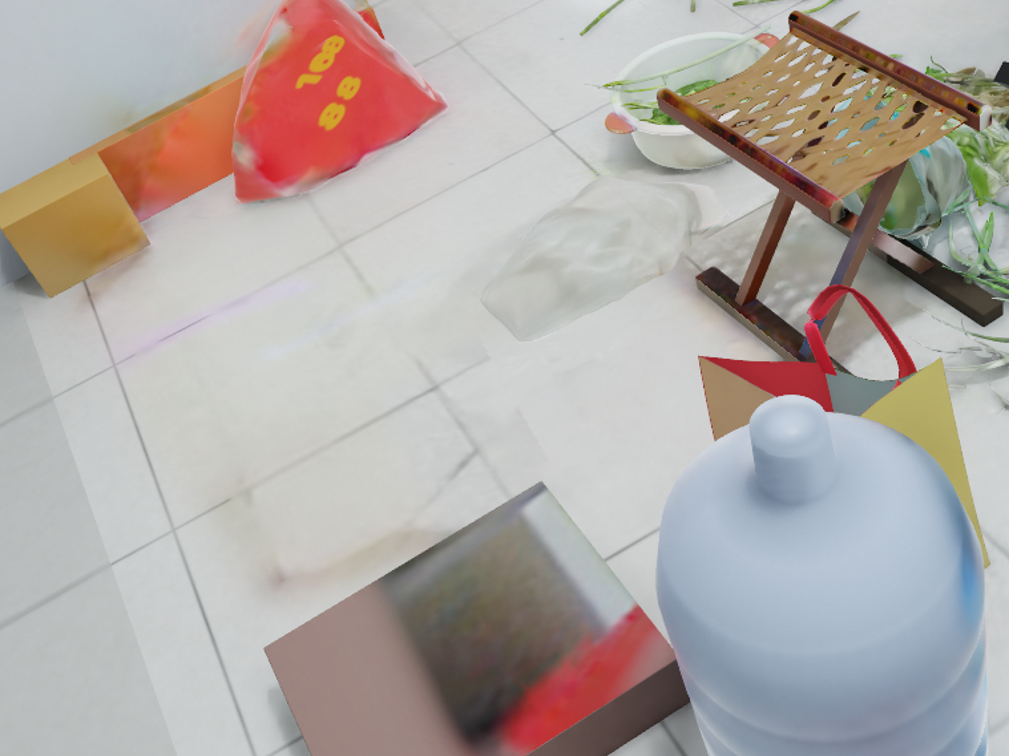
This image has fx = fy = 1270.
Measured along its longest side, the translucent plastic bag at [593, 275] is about 1.2 ft.
